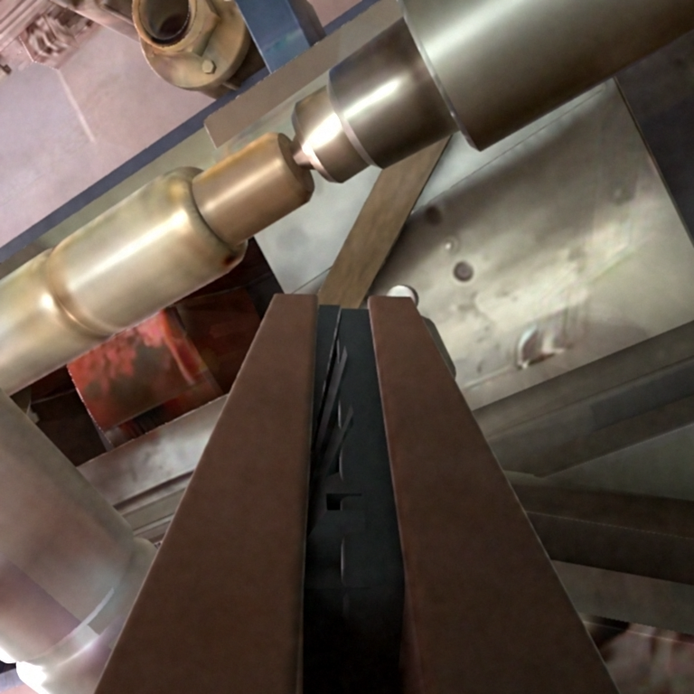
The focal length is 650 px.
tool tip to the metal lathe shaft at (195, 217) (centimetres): 14
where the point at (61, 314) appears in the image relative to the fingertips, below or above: above
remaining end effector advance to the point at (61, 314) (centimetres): 14
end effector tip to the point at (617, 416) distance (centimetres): 23
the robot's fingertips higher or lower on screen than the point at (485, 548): higher
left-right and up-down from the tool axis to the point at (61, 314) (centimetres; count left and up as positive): [+9, -5]
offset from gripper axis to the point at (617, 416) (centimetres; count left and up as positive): [-11, -10]
